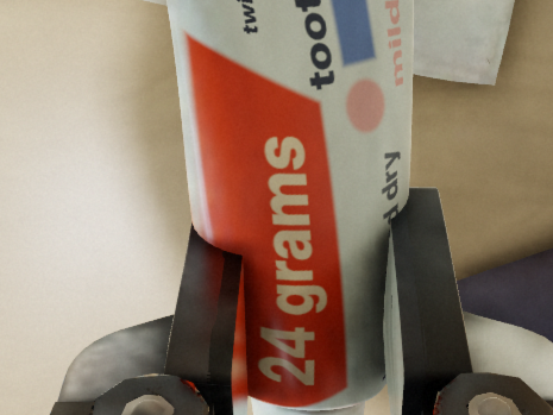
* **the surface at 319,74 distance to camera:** 10.3 centimeters
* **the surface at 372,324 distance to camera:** 11.1 centimeters
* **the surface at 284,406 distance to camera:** 11.2 centimeters
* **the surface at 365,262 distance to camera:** 10.8 centimeters
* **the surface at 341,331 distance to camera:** 10.9 centimeters
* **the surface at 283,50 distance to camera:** 10.2 centimeters
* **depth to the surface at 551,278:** 19.9 centimeters
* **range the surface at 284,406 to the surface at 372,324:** 1.6 centimeters
